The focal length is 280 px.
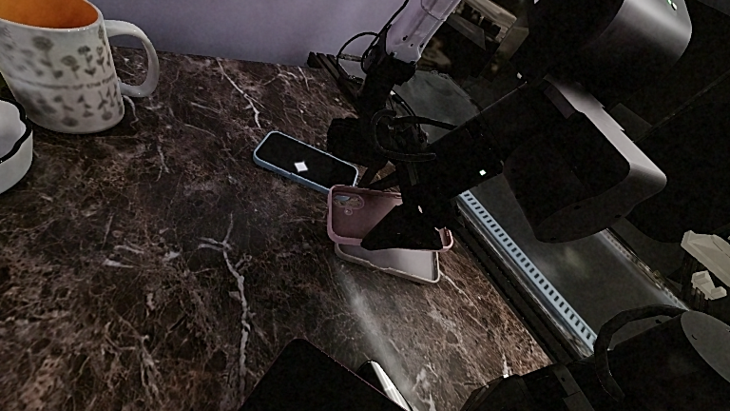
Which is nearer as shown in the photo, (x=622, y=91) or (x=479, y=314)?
(x=622, y=91)

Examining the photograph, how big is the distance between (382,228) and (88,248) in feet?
0.886

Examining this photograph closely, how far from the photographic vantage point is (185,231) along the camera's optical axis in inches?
11.76

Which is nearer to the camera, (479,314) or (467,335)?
(467,335)

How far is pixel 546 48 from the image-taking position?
0.595 feet

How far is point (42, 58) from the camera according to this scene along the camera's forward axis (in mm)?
252

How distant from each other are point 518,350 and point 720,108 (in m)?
1.600

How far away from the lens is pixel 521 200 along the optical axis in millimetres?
197

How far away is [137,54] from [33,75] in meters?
0.223

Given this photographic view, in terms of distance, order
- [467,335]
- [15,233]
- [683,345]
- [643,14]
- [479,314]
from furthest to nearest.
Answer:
[479,314]
[467,335]
[15,233]
[683,345]
[643,14]

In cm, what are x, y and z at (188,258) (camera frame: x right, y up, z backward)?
(-17.9, -5.4, -28.3)

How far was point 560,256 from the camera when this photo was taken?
1.811 feet

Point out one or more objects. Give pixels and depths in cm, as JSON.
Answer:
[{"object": "black phone", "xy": [331, 170], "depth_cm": 43.2}, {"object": "light blue phone case", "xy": [259, 163], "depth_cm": 39.1}]

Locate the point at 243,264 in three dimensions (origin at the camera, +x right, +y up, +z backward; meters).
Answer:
(-0.131, -0.064, -0.301)

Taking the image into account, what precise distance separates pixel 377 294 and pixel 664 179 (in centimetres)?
27.1

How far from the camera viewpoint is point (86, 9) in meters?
0.289

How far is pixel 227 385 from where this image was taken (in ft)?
0.763

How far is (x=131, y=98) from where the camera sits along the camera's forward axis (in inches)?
15.07
